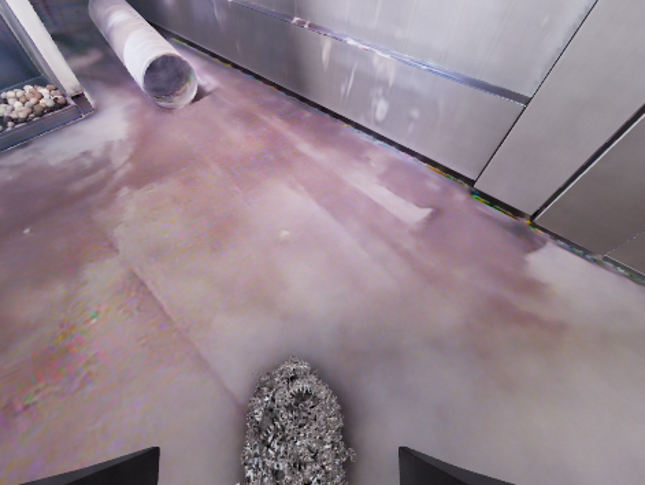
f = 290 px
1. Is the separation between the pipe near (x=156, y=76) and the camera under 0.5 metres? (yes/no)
yes
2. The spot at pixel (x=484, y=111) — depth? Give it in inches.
8.7 inches, roughly.
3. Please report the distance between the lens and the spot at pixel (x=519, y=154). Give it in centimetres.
Around 21.8 centimetres.
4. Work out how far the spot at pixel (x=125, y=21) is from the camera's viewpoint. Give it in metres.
Depth: 0.321 metres.
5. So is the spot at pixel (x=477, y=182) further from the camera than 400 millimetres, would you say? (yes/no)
no
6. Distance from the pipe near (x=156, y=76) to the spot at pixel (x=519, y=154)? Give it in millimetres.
About 431 millimetres.
